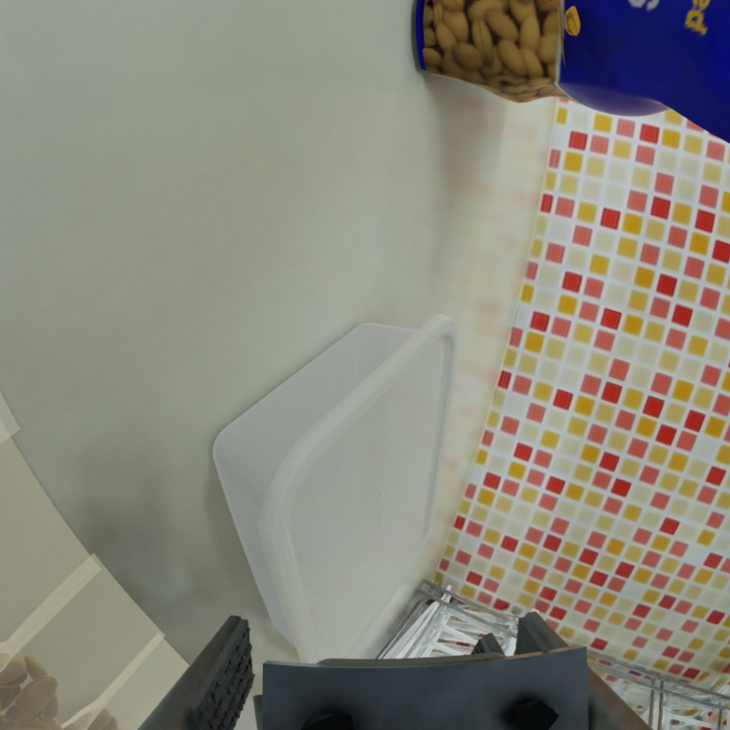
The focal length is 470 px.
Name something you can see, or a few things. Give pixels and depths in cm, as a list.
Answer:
- white dish drying rack [664,715]: 34.9 cm

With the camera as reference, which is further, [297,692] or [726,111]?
[726,111]

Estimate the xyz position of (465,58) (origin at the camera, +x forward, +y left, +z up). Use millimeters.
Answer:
(163, -42, 126)

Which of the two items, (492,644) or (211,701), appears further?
(492,644)

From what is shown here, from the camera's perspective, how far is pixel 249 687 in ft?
0.384

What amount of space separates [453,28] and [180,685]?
0.233 m

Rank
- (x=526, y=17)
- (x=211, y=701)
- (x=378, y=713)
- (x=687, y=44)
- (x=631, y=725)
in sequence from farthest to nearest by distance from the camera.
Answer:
1. (x=526, y=17)
2. (x=687, y=44)
3. (x=211, y=701)
4. (x=631, y=725)
5. (x=378, y=713)

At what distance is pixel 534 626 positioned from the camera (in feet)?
0.391

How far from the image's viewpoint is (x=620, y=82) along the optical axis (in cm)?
14.0

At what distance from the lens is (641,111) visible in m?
0.158

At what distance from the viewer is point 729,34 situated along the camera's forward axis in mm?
95

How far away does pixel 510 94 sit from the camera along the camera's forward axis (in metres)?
0.178

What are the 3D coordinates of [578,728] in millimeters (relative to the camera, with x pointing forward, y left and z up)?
(29, -18, -31)

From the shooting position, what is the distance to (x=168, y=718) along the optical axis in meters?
0.072

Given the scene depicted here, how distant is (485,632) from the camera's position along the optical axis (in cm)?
52.2

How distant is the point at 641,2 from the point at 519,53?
2.23 inches

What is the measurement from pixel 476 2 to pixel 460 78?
0.120ft

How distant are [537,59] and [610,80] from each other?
1.20 inches
